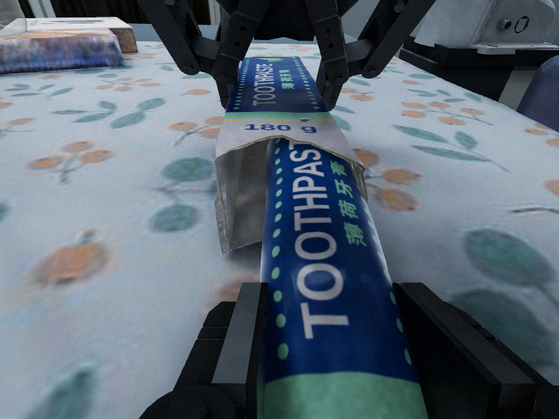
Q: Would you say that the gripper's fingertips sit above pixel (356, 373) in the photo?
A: yes
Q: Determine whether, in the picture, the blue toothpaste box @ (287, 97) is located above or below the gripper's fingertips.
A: above
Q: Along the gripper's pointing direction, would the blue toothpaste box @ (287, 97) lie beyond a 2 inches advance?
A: yes
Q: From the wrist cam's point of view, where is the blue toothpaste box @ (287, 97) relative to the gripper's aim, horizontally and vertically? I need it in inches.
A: left by 0 inches; up by 3 inches
